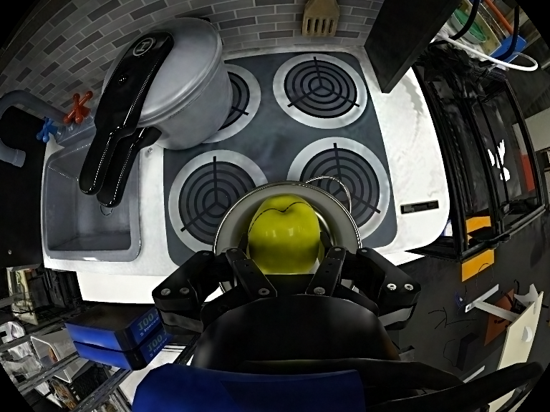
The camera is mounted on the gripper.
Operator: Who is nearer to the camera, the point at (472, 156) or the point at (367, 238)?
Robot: The point at (367, 238)
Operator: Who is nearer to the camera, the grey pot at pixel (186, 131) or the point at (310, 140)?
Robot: The grey pot at pixel (186, 131)
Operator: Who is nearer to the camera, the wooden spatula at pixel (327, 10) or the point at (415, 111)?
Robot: The wooden spatula at pixel (327, 10)
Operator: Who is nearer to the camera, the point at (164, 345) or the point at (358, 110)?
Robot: The point at (358, 110)
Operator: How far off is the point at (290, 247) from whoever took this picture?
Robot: About 14.8 cm
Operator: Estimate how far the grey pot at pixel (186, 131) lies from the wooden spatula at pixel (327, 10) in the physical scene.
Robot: About 20.5 cm
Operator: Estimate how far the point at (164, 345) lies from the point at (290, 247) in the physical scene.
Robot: About 105.8 cm
